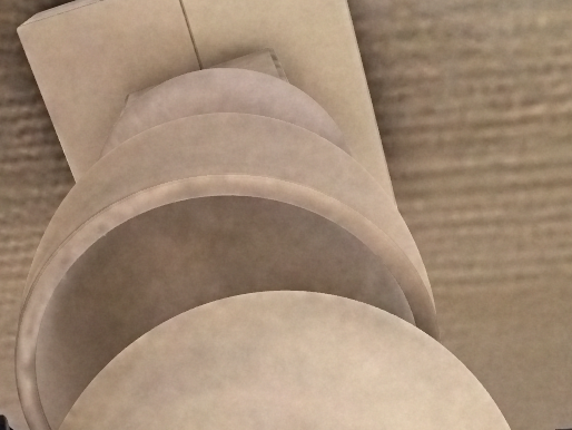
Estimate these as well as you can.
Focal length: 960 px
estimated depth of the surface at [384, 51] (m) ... 0.20
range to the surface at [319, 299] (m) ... 0.08
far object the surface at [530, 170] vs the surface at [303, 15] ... surface at [530, 170]
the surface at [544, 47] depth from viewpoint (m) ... 0.20
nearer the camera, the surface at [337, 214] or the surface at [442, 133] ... surface at [337, 214]
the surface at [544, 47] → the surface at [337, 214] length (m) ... 0.12
